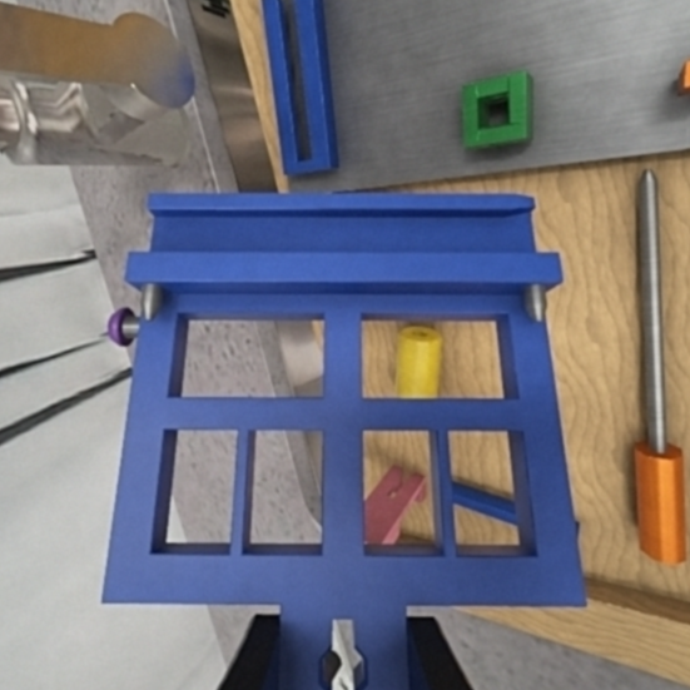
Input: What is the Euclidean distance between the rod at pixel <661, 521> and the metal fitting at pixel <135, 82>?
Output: I'd say 12 inches.
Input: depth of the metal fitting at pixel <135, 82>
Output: It's roughly 7 inches from the lens.
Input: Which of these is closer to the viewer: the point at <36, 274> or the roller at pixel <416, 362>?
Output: The roller at pixel <416, 362> is nearer.
